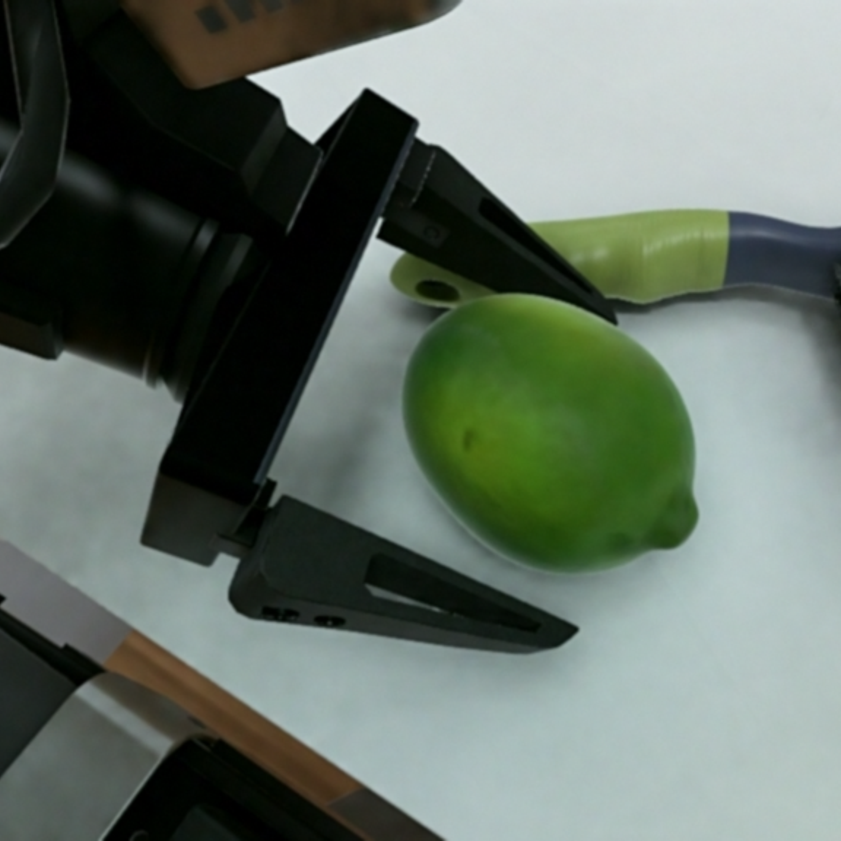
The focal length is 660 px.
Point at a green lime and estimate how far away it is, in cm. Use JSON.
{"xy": [548, 411], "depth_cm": 13.6}
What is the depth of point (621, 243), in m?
0.211
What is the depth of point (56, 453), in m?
0.227
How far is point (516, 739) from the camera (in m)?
0.159
